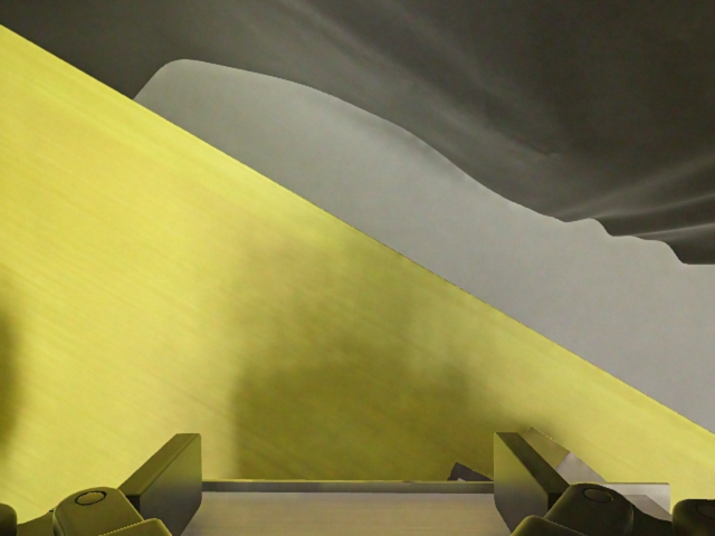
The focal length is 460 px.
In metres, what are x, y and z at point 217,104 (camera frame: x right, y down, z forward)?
(-0.295, -0.344, 0.959)

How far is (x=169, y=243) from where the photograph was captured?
0.726ft

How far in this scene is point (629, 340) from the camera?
3.158ft

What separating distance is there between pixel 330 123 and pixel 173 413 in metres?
0.829

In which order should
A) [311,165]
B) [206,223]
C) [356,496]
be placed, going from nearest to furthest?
[356,496] < [206,223] < [311,165]

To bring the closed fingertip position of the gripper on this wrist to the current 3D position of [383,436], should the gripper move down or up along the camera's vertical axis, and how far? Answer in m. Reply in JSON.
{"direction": "down", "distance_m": 0.024}

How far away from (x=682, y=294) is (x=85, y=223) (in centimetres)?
110.5

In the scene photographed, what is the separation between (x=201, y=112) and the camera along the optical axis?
95.9 cm

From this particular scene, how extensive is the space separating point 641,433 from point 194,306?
0.226m

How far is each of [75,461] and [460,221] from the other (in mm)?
842

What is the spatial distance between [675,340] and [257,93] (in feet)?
3.353

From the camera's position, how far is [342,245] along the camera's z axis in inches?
8.71

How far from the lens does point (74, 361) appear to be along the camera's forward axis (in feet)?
0.726

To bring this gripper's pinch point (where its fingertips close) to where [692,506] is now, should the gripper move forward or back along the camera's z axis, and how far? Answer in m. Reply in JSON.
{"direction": "back", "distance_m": 0.062}

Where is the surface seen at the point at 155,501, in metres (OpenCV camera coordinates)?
(-0.046, 0.053, 0.104)

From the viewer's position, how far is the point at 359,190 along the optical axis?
0.961 m

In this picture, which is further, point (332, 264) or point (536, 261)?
point (536, 261)

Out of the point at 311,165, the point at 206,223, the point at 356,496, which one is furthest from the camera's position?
the point at 311,165

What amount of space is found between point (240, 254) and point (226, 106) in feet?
2.752

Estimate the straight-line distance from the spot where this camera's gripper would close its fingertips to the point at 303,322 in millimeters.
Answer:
84

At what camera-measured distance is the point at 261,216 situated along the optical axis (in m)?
0.221

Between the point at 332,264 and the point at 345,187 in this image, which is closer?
the point at 332,264

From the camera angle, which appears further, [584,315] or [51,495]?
[584,315]

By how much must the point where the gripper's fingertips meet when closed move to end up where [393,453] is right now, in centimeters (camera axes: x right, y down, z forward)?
(2.1, 3.2, 7.4)

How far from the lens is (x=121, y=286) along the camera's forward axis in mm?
221

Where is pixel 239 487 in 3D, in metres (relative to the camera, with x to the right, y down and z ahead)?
(-0.038, 0.070, 0.146)

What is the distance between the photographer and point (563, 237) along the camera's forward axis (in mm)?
961
